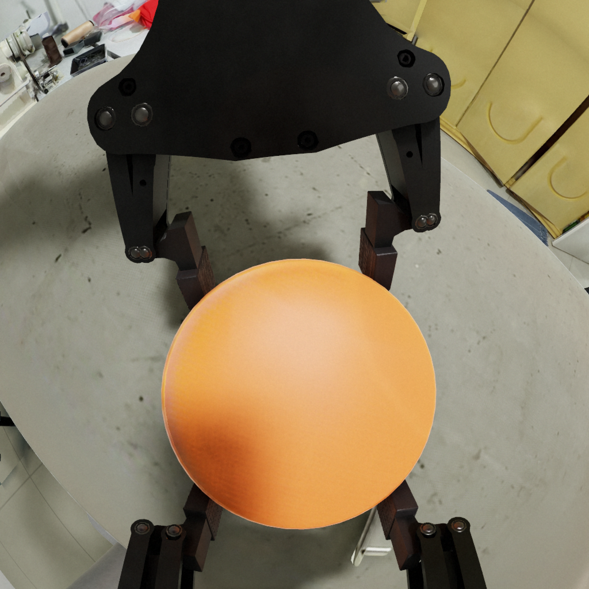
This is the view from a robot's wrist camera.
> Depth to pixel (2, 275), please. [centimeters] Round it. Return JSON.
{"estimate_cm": 15}
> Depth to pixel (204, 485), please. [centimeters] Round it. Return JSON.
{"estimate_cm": 7}
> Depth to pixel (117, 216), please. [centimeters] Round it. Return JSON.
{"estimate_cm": 17}
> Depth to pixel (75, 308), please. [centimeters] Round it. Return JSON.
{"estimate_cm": 15}
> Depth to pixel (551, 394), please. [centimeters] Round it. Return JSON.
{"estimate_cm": 15}
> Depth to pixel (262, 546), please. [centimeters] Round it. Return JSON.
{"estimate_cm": 12}
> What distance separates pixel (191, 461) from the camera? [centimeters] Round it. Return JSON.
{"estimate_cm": 8}
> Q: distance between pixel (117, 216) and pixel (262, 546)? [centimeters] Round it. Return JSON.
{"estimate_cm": 21}
